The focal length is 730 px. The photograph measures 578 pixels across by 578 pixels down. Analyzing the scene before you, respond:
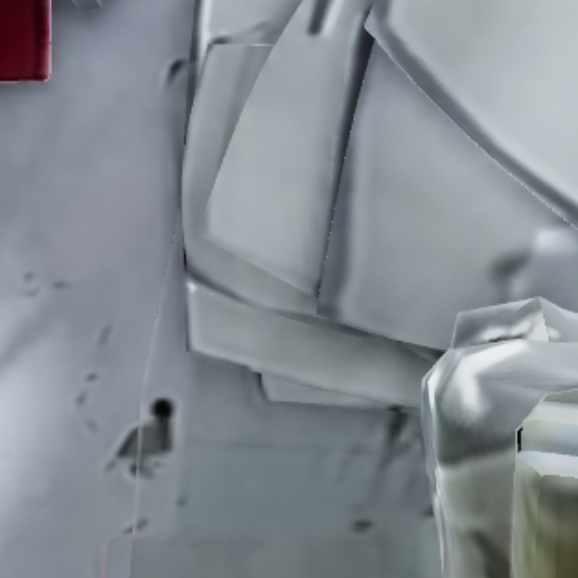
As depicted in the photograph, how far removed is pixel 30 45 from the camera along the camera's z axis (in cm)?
19.4

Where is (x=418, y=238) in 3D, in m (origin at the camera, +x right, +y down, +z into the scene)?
(0.032, -0.014, 0.186)

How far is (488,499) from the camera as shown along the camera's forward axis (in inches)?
4.19

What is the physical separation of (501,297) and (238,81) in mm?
87

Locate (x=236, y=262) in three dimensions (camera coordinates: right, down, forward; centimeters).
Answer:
(-1.4, -0.8, 19.2)

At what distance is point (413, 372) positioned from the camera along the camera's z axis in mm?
195

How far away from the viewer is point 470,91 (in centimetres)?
18.1

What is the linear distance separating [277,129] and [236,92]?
0.016 meters

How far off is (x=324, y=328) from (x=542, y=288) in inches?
2.14

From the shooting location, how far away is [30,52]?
0.194 metres

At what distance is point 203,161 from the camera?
19.2cm

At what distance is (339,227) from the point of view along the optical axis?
183 millimetres

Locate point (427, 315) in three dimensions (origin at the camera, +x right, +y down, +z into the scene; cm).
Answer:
(3.4, 0.5, 18.7)

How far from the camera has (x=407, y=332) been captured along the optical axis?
7.37 inches

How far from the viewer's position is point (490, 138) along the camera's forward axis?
182 mm
